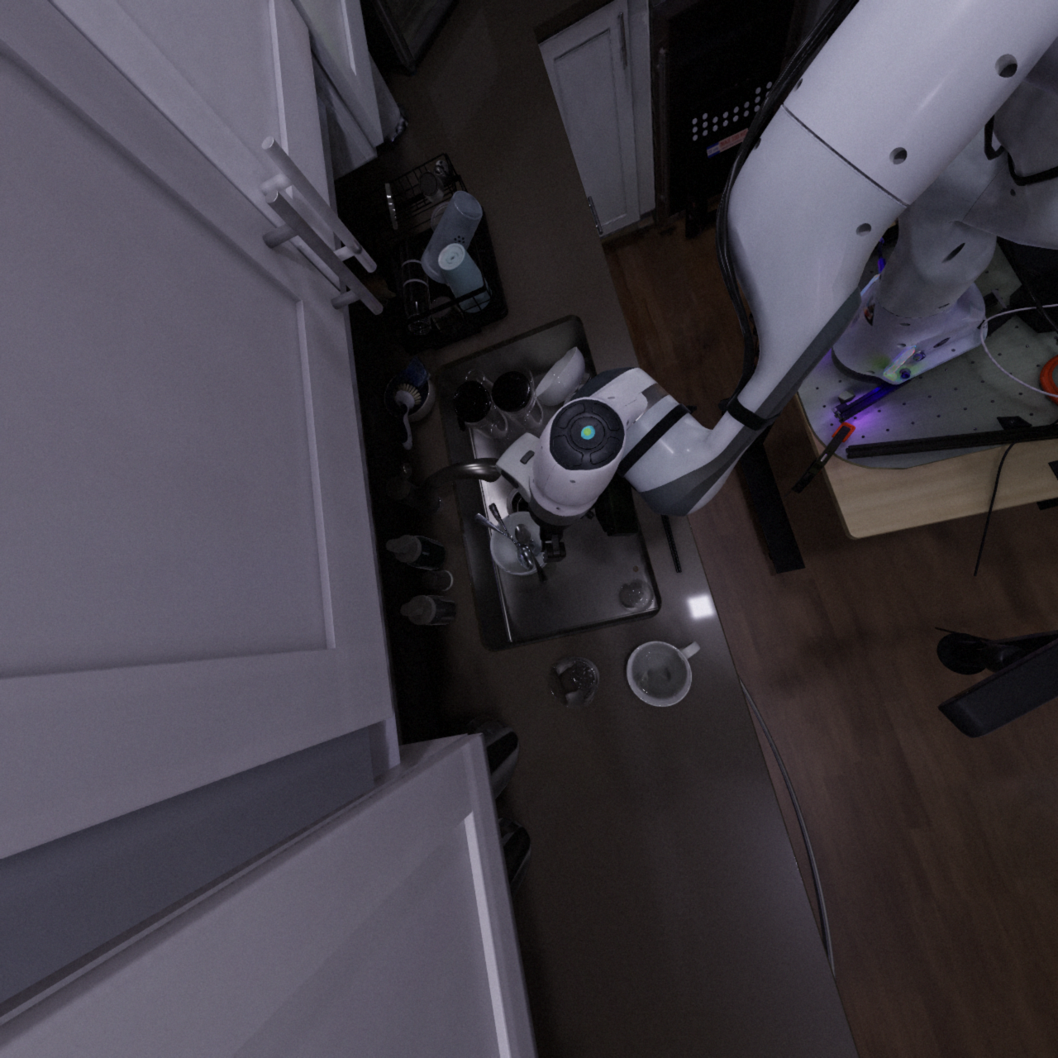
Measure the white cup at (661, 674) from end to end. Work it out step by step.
Physical size ≈ 11.1 cm
Opposite edges: (626, 674), (691, 674)
Apparent size = 691 - 626 = 65 px
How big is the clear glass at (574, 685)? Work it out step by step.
Physical size ≈ 8.9 cm
Opposite edges: (574, 656), (574, 708)
Apparent size = 708 - 656 = 52 px
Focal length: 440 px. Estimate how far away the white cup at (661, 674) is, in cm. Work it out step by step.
Depth = focal length · physical size / apparent size = 440 · 11.1 / 65 = 75.1 cm
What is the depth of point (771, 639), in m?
1.593
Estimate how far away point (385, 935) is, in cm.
28.7
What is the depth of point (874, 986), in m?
1.342
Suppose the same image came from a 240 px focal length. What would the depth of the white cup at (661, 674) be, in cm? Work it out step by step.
Depth = focal length · physical size / apparent size = 240 · 11.1 / 65 = 41.0 cm
